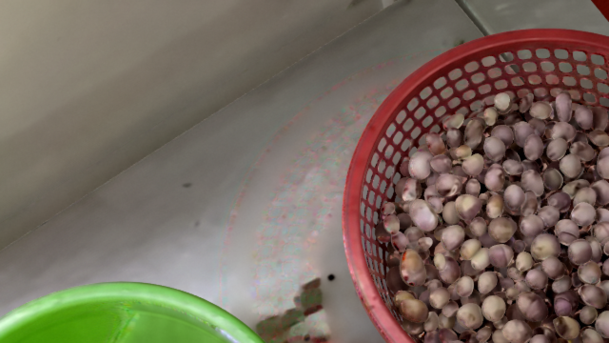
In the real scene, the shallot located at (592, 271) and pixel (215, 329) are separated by 35 centimeters, point to point.
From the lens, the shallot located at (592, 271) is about 152 centimeters away.
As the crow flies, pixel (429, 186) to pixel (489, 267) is 9 centimeters.
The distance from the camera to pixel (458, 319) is 151 centimeters.
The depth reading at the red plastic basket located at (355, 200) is 152 centimeters.
